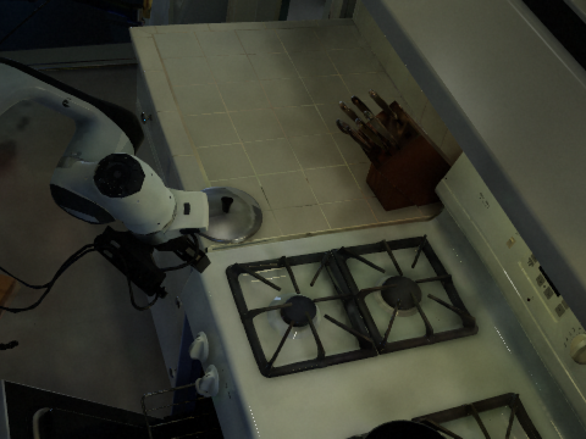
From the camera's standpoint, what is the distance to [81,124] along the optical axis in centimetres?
122.4

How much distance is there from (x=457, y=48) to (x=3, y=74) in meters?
0.614

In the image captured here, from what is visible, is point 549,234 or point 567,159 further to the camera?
point 567,159

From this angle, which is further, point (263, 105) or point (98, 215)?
point (263, 105)

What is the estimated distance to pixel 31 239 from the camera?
2721 mm

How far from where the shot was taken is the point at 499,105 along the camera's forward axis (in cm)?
96.6

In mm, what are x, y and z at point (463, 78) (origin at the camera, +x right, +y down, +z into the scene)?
(216, -179, 1004)

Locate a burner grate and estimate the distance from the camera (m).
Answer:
(324,360), 1.460 m

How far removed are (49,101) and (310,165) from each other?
769 mm

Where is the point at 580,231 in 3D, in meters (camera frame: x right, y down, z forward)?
(0.305, 0.012, 0.837)

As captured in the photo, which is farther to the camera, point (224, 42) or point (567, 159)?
point (224, 42)

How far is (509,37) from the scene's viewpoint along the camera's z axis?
3.396 ft

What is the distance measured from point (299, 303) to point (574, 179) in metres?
0.768

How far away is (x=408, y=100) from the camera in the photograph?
6.690 ft

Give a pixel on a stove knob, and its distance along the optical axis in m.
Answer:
[206,381], 1.464 m

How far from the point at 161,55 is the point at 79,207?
92.1 centimetres

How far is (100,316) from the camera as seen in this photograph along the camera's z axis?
2.553 metres

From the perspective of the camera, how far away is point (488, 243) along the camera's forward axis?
1.546 m

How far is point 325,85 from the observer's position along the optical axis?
204.6cm
